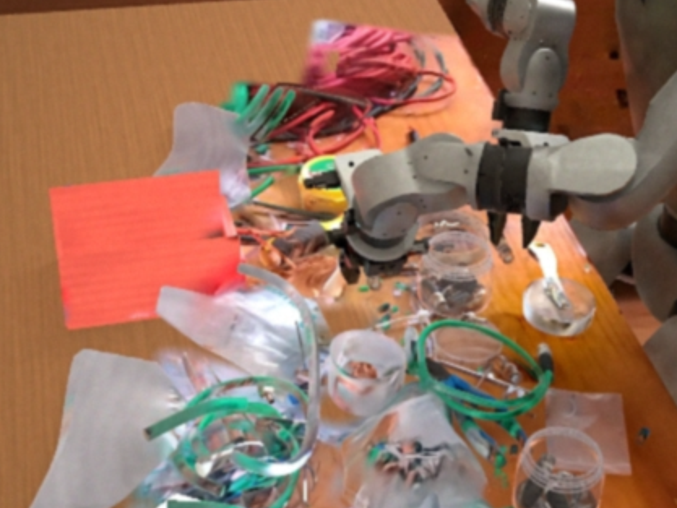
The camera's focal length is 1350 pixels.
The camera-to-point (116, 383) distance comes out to 120.0 cm.
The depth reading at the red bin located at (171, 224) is 137.2 cm.
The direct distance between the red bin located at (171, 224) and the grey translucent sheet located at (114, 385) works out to 22.9 cm.
